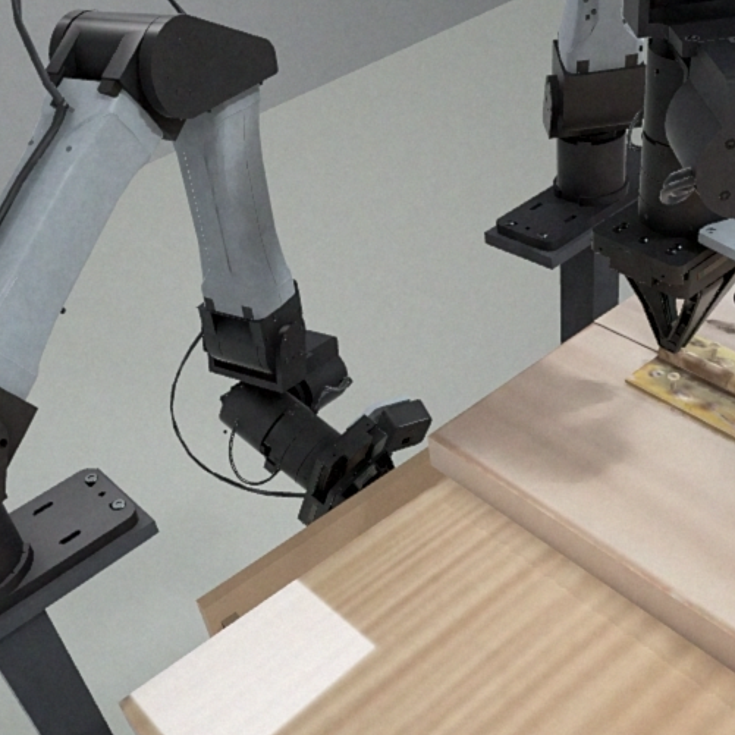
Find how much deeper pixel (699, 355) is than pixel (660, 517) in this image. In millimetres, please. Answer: Approx. 111mm
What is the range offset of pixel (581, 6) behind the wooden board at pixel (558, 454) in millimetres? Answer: Approx. 114mm
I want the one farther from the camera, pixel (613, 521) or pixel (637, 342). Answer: Pixel (637, 342)
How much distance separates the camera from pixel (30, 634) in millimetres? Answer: Approx. 616mm
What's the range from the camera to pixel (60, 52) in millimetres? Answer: Approx. 599mm
